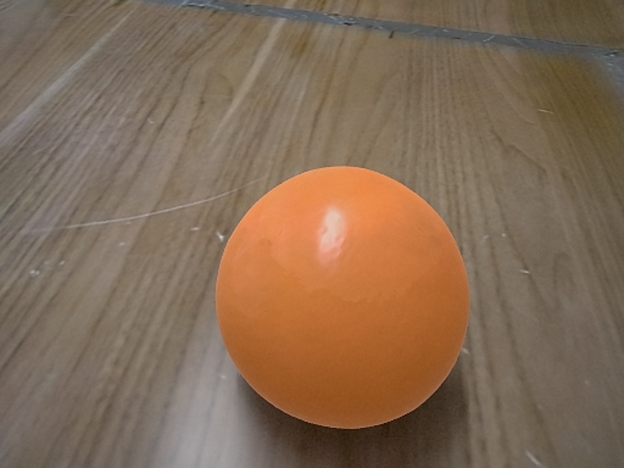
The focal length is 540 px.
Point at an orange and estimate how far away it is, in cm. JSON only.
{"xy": [371, 268], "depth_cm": 12.9}
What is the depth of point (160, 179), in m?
0.257
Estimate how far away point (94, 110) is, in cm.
29.8
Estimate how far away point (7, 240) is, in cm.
22.3
